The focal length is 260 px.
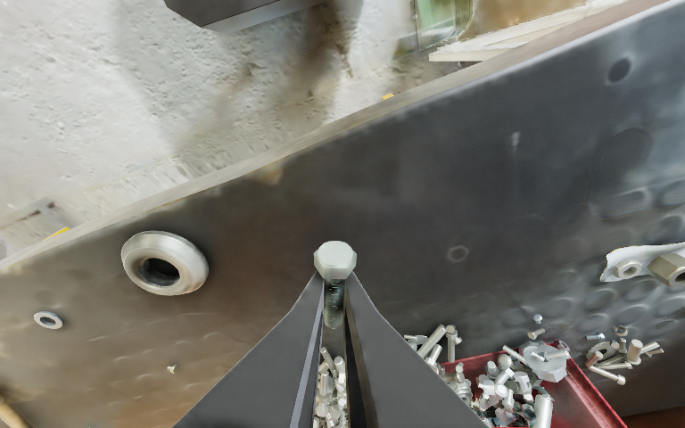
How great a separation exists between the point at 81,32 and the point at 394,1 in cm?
110.8

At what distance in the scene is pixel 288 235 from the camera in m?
0.158

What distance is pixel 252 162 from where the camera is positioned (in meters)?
0.158

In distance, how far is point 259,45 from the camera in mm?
947

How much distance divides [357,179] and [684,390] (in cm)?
43.0

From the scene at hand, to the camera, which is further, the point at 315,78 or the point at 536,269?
the point at 315,78

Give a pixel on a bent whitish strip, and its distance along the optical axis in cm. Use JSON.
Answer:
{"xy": [647, 251], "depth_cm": 16.8}

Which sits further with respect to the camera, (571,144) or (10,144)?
(10,144)

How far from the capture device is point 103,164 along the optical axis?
1155mm

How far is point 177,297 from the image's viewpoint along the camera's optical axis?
182 millimetres

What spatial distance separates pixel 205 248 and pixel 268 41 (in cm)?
103.4

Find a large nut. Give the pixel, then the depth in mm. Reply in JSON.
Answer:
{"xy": [674, 264], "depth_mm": 161}

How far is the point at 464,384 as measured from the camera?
0.704ft

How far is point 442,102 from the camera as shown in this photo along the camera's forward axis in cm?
12.2

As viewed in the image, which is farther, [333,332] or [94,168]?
[94,168]

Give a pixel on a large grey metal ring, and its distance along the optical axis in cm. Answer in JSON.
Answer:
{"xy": [169, 250], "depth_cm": 14.9}

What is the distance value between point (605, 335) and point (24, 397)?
0.528 m

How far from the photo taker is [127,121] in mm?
1068

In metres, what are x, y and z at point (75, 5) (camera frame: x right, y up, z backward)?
(-0.906, 0.707, -0.876)

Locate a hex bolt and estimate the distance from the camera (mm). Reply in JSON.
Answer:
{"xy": [339, 258], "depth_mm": 92}

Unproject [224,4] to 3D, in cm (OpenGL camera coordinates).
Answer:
(-31.6, 56.2, -69.1)
